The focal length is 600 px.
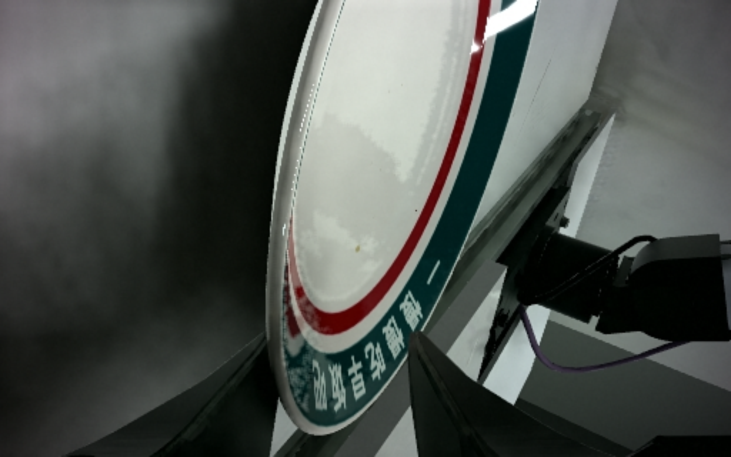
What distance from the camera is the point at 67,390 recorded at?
12.4cm

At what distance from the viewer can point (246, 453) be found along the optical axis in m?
0.118

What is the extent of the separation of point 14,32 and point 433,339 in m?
0.275

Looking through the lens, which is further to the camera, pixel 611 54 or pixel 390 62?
pixel 611 54

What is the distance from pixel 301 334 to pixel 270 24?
0.079 m

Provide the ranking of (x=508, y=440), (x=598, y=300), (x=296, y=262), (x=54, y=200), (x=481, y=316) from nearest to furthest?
(x=508, y=440), (x=54, y=200), (x=296, y=262), (x=481, y=316), (x=598, y=300)

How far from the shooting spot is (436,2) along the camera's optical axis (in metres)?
0.193

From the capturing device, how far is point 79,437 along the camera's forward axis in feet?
0.433

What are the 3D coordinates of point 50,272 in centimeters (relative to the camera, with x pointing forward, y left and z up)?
(11.0, 5.8, -0.8)

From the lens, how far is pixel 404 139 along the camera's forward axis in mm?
210

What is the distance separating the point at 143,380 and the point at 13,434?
0.107ft

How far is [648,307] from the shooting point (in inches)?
16.71

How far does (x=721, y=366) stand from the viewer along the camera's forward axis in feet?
2.514

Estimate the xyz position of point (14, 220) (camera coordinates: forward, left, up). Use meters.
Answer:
(0.100, 0.059, 0.001)

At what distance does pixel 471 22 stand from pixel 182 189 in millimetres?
148

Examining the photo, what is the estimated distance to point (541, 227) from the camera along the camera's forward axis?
19.24 inches

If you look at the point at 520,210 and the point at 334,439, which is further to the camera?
the point at 520,210

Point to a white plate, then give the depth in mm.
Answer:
(347, 147), 167 mm
